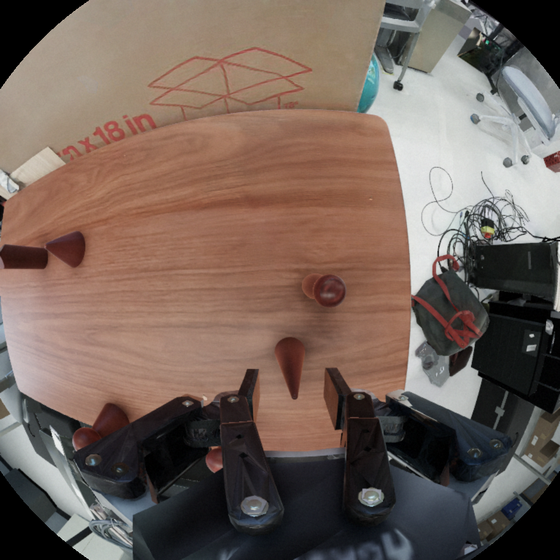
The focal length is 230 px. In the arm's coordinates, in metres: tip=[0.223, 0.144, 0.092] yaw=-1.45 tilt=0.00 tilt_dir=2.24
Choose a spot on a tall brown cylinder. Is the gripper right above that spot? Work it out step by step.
Tall brown cylinder: pixel (20, 260)
Spot straight below the gripper: (289, 355)
Gap right in the image ≈ -0.291 m
Gap up in the image ≈ 0.085 m
Image right, in the arm's axes = (cos(yaw), sin(yaw)) = (cos(-1.45), sin(-1.45)) = (0.121, -0.993)
Image up, in the arm's axes = (-sin(yaw), cos(yaw)) = (0.993, 0.121)
Move = gap right * image right + gap up * image up = -0.291 * (0.121, -0.993) + 0.085 * (0.993, 0.121) = (0.049, 0.299) m
New position = tip + move = (0.223, 0.144) + (0.049, 0.299) = (0.272, 0.443) m
Length of the move = sqrt(0.049^2 + 0.299^2) = 0.303 m
Lined up (within 0.02 m)? 0.303 >= 0.02, so no
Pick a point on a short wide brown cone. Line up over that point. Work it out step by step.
Short wide brown cone: pixel (73, 253)
Spot straight below the gripper: (289, 355)
Gap right in the image ≈ -0.216 m
Gap up in the image ≈ 0.090 m
Image right, in the arm's axes = (cos(yaw), sin(yaw)) = (cos(-1.45), sin(-1.45)) = (0.121, -0.993)
Image up, in the arm's axes = (-sin(yaw), cos(yaw)) = (0.993, 0.121)
Move = gap right * image right + gap up * image up = -0.216 * (0.121, -0.993) + 0.090 * (0.993, 0.121) = (0.063, 0.225) m
New position = tip + move = (0.223, 0.144) + (0.063, 0.225) = (0.286, 0.369) m
Length of the move = sqrt(0.063^2 + 0.225^2) = 0.234 m
Already lined up (within 0.02 m)? 0.234 >= 0.02, so no
